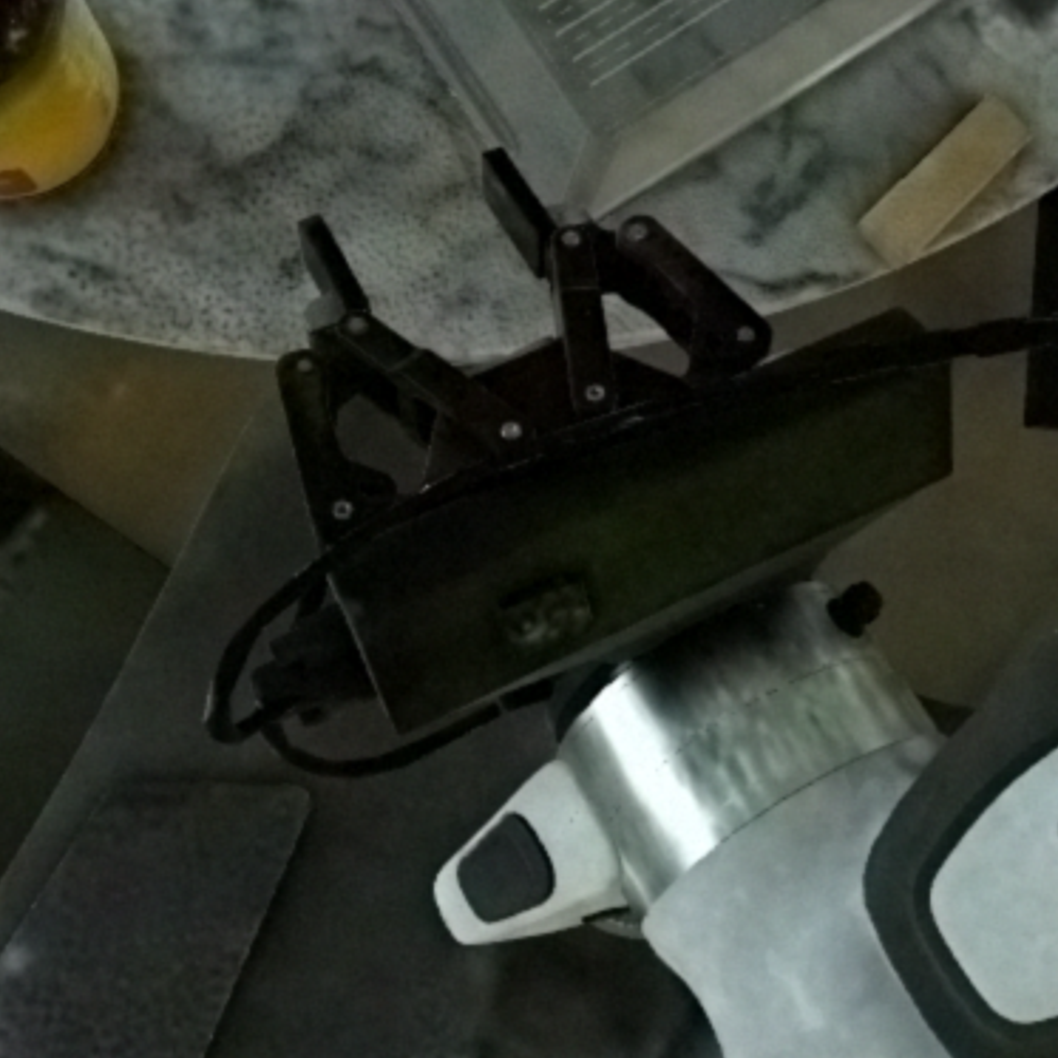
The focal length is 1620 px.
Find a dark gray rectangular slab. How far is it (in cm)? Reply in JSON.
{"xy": [146, 1016], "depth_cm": 83.6}
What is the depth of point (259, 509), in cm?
88.3
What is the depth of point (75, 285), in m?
0.601
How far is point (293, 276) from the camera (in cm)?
61.4
